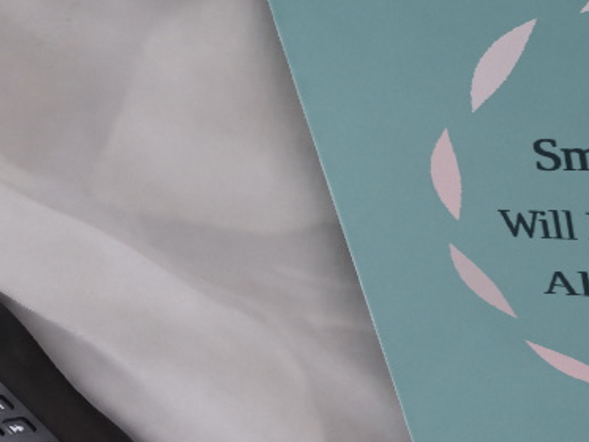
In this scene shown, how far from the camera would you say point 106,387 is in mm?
330

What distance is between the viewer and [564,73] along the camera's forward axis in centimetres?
19.1

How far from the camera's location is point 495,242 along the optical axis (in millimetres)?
223

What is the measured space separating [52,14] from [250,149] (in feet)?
0.16

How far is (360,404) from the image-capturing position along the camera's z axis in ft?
0.99

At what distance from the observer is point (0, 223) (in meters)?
0.28

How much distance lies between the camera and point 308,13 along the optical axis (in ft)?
0.66

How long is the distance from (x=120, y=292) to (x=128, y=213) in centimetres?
4.0

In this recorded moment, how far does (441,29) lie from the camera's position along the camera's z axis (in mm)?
193

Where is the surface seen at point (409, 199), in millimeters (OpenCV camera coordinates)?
(22, -4, 223)

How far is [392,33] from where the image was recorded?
7.76 inches

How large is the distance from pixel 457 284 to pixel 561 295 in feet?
0.07

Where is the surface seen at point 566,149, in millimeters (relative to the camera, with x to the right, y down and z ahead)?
(47, -12, 202)

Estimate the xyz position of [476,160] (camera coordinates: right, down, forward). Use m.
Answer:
(0.033, -0.011, 0.211)

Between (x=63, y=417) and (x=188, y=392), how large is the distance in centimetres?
4.2

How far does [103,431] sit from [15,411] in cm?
2.9

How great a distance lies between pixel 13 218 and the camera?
0.27 m

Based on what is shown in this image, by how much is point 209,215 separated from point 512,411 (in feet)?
0.26
